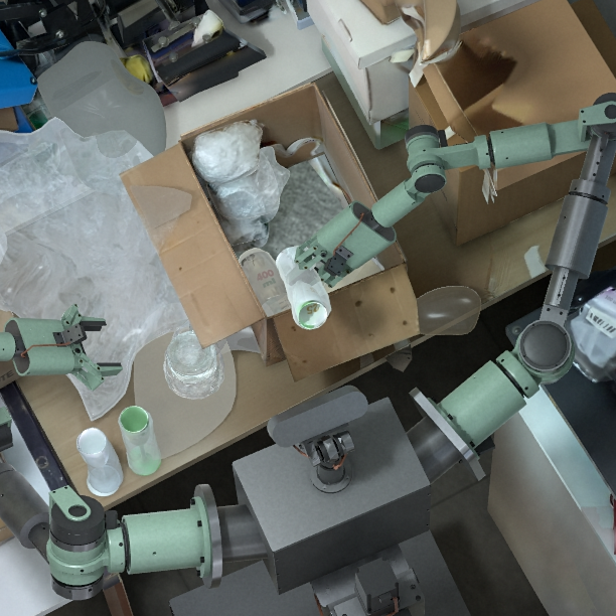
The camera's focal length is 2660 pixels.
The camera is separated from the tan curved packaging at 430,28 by 4.60 m.
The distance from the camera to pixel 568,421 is 4.69 m.
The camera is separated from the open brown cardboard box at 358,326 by 4.70 m.
